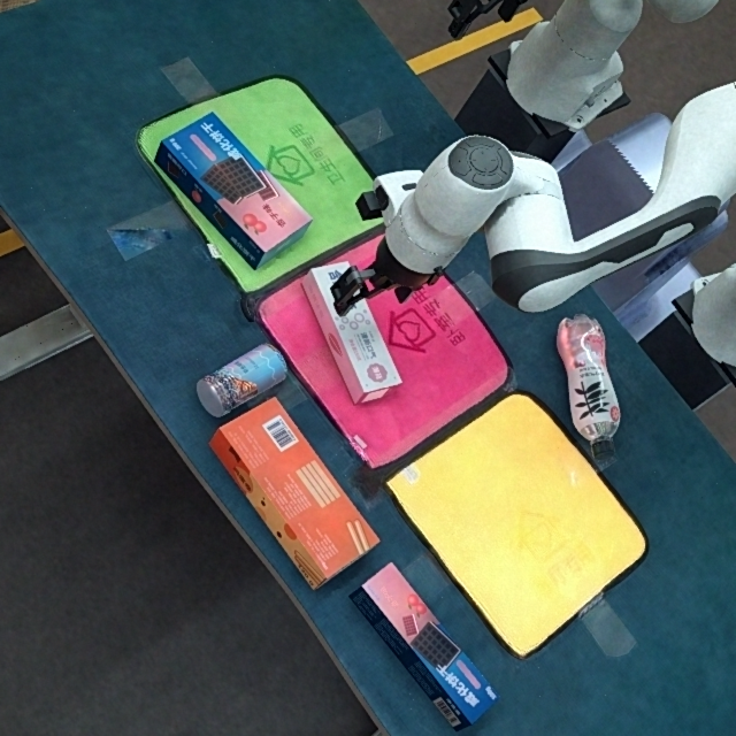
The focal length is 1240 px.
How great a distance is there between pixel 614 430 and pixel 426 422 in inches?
10.71

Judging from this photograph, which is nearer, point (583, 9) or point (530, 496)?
point (530, 496)

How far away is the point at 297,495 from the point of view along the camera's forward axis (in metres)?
1.50

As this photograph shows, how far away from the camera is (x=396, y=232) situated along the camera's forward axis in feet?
4.71

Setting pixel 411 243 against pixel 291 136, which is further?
pixel 291 136

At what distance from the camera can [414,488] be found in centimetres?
162.3

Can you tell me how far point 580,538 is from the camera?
167.9 centimetres

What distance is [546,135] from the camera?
2.01 m

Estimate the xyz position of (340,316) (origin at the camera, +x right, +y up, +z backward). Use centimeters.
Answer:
(-3.5, 6.5, -158.5)

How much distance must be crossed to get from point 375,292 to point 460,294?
0.29 m

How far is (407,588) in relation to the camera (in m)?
1.51

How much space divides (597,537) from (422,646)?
0.34 m

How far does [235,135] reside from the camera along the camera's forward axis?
5.836 ft

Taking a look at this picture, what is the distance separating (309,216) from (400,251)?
29.1cm

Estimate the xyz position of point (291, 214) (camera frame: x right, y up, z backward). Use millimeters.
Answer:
(-104, 209, -1689)

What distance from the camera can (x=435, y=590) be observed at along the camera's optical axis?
157.1cm

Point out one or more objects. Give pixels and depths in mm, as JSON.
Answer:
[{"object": "green cloth", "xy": [276, 117], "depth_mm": 1821}, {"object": "yellow cloth", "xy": [538, 488], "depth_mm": 1692}, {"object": "orange snack box", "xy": [255, 454], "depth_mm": 1508}, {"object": "drink bottle", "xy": [591, 384], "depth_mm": 1735}]

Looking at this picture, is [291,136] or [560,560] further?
[291,136]
